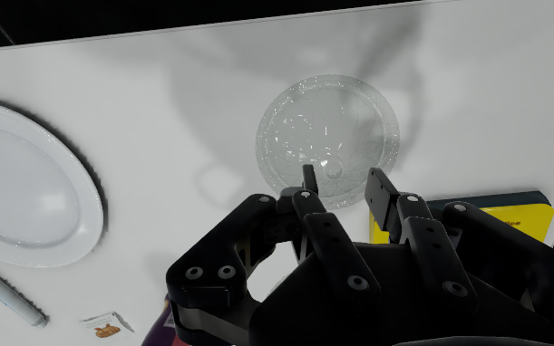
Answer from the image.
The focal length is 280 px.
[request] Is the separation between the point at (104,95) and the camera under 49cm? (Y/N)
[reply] Y
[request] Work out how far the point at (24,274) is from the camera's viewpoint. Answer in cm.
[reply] 33.5
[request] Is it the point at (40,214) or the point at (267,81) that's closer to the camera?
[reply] point at (267,81)
